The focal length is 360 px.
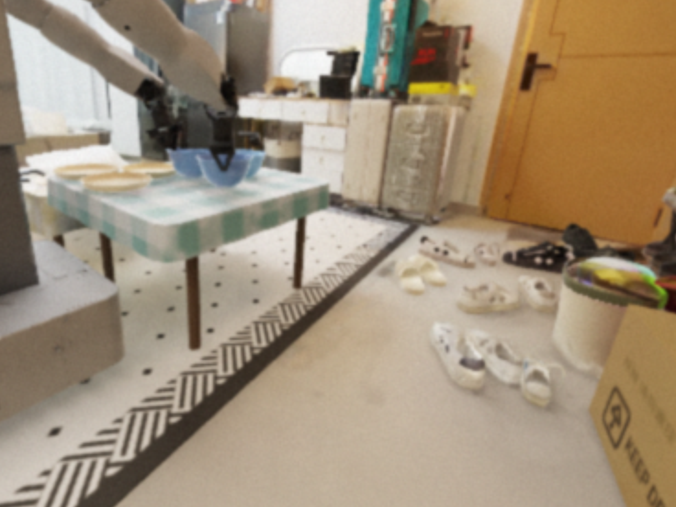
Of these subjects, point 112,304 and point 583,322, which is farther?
point 583,322

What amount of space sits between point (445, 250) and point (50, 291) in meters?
1.602

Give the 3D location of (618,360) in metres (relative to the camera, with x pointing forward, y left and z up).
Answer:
(0.963, -0.604, -0.221)

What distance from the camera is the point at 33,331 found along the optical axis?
655 millimetres

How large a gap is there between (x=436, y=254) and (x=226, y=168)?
4.032 feet

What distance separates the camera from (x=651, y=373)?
827 mm

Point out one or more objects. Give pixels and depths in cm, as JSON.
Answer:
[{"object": "white trainer", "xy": [461, 370], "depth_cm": 105.8}, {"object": "blue bowl", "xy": [226, 177], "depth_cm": 96.6}]

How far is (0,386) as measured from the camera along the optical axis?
63.5 cm

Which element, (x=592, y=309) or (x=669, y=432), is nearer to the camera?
(x=669, y=432)

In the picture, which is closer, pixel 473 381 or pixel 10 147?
pixel 10 147

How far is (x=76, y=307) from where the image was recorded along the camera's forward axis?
72.4 centimetres

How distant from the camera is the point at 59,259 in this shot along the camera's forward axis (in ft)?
2.978

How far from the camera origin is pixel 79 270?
868mm

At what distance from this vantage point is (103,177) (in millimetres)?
1002

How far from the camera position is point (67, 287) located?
78.7 cm

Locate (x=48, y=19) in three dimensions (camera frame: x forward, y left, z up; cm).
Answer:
(76.5, 77.5, 63.0)

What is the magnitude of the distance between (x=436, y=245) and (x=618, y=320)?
0.844 m

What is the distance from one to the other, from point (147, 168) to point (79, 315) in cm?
68.7
